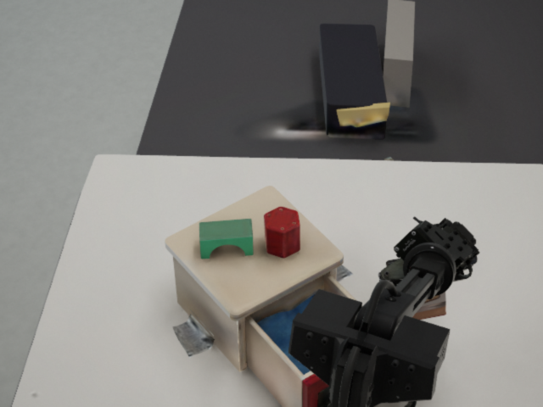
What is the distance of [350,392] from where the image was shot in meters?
0.766

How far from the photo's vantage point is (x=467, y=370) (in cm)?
121.9

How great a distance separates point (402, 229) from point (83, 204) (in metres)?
0.422

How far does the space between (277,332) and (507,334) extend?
0.905 ft

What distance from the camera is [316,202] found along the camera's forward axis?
1.423 meters

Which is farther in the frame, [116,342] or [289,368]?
[116,342]

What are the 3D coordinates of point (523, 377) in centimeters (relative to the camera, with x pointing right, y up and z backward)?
(28.2, -19.6, -120.9)

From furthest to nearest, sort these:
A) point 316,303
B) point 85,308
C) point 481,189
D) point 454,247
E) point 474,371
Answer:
point 481,189
point 85,308
point 474,371
point 454,247
point 316,303

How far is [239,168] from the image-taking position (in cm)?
147.6

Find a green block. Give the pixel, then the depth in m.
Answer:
[220, 228], 1.202 m

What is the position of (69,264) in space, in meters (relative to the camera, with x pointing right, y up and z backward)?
(-0.254, -0.076, -1.354)

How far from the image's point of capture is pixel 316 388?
1.112m

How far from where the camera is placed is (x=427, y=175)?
1.455 meters

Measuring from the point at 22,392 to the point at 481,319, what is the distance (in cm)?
53.7

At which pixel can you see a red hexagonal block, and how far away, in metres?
(279, 242), 1.190 metres

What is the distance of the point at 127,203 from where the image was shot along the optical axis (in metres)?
1.432

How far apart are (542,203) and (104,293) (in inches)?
22.69

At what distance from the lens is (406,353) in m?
0.755

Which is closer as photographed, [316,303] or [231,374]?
[316,303]
